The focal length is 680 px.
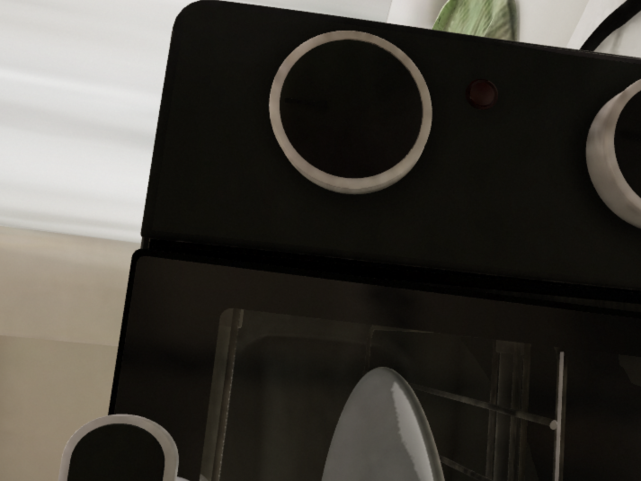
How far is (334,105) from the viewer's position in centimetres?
17.2

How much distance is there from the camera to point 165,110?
0.19m

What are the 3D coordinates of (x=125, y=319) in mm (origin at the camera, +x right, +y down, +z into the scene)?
(-49, 20, 174)

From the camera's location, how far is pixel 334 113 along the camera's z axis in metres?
0.17

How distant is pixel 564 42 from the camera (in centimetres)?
37.9

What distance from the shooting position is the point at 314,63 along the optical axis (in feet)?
0.57

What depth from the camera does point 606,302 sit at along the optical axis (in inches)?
7.59

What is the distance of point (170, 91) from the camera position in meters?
0.19

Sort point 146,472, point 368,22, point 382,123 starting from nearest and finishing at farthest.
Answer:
point 146,472
point 382,123
point 368,22

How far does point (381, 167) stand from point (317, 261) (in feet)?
0.11

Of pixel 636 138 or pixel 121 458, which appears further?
pixel 636 138

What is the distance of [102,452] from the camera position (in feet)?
0.46

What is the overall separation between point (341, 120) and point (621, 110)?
0.07 m

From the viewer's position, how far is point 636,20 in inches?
12.42

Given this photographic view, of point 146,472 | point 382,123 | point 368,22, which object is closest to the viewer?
point 146,472

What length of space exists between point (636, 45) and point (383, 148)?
203 mm

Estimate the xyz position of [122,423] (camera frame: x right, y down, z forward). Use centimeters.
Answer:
(-4.1, 3.7, 14.2)

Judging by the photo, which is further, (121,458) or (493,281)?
(493,281)

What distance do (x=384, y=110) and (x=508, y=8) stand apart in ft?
1.03

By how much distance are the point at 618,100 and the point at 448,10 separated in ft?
1.24

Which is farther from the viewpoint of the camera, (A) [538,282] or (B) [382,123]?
(A) [538,282]

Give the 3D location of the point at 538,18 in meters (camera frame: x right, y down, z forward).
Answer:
(0.133, -0.135, 0.411)

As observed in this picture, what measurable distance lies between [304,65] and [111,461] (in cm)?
10.2
